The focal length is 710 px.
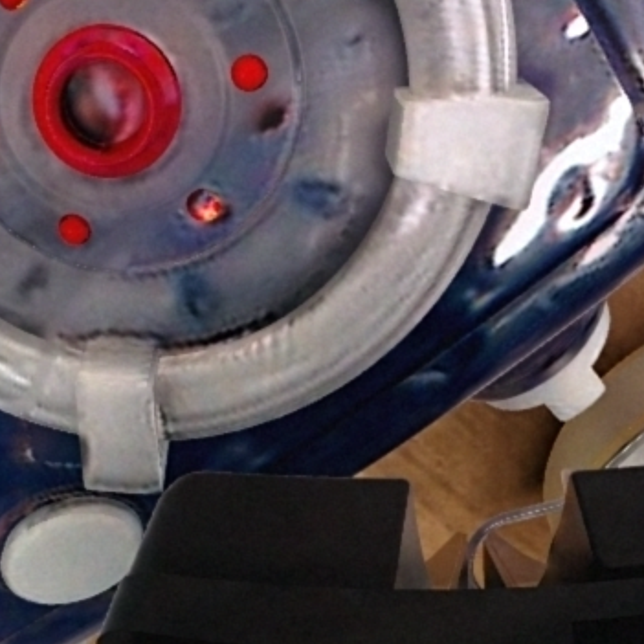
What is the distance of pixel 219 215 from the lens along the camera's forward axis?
7.2 cm

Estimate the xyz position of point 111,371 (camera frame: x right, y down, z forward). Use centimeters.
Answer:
(-2.3, 0.6, 7.7)

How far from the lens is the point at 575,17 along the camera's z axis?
0.065 m

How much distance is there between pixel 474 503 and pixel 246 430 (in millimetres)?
99

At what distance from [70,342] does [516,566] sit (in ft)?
0.252

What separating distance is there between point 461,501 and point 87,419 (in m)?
0.117

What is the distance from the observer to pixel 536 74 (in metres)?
0.069

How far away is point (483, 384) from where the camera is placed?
9.6 cm

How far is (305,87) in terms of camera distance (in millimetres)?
66

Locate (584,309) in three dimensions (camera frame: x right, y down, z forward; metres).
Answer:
(0.035, -0.001, 0.090)

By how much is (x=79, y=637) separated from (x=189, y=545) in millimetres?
92

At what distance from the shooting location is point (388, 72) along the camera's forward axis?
0.066 meters

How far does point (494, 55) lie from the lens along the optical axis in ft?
0.196

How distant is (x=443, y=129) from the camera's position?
63mm

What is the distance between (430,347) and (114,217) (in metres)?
0.040

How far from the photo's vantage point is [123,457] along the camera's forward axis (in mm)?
78

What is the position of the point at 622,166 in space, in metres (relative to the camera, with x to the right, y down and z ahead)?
(0.035, -0.018, 0.075)
